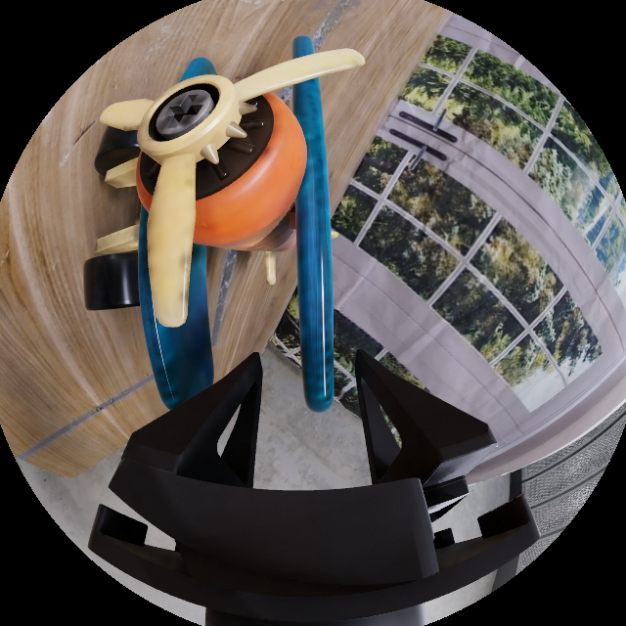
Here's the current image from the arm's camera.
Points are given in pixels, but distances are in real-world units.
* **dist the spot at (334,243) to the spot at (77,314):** 19.2 inches
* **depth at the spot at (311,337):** 3.7 inches
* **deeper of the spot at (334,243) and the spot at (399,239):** the spot at (334,243)
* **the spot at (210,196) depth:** 2.4 inches
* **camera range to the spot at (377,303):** 19.7 inches
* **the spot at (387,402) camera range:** 2.7 inches
